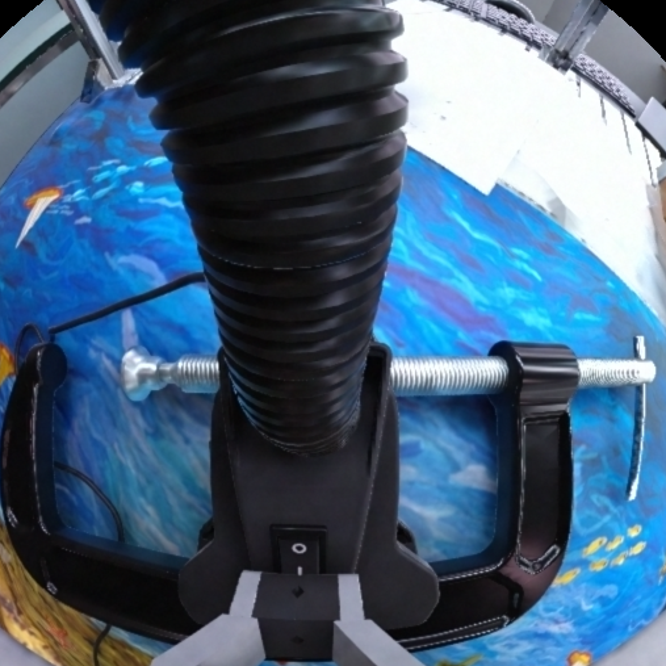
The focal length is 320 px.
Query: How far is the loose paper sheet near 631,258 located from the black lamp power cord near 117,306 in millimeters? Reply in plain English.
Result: Just about 331 mm.
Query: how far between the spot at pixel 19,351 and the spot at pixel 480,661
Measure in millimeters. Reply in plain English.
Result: Around 352 mm.
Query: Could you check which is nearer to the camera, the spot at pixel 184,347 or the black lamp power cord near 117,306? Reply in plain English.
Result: The black lamp power cord near 117,306 is nearer.
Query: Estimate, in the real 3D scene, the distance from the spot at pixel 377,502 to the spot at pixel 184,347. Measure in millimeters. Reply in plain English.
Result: Around 111 mm, point to point.
